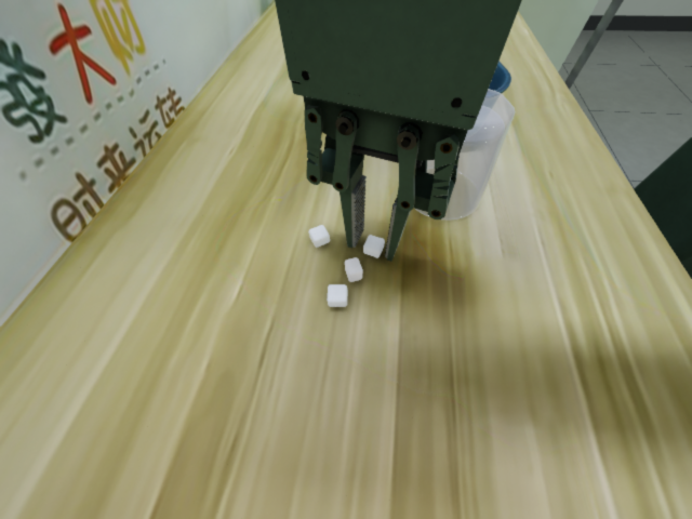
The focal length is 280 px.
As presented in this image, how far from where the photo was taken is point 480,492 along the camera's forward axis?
0.546 ft

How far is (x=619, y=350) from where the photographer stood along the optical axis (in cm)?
20.7

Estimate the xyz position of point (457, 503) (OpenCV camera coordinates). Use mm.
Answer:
(66, 144, 164)

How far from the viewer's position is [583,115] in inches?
14.46

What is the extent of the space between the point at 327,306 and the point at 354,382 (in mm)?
63

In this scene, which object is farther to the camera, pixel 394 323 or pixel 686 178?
pixel 686 178

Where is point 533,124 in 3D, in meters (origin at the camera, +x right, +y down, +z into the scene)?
(0.243, -0.174, 0.360)

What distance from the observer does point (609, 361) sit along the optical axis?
20.3 cm

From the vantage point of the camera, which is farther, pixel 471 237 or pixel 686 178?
pixel 686 178

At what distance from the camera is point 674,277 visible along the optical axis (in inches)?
9.34

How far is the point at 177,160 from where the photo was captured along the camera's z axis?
1.139ft

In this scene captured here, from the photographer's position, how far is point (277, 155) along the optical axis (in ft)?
1.13

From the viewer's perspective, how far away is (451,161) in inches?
5.63

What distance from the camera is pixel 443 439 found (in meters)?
0.18

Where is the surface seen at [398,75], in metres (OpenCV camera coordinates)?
(0.022, -0.078, 0.117)

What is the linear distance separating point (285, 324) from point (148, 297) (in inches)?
5.03

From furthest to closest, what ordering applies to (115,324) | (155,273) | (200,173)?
(200,173) → (155,273) → (115,324)

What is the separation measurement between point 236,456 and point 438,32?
0.25 meters

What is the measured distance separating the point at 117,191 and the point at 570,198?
498 mm

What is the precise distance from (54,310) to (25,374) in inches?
2.07

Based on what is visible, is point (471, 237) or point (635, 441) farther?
point (471, 237)

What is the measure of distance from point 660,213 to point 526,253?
0.35m

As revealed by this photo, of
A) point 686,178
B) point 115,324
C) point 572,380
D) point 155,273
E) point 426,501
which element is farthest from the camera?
point 686,178
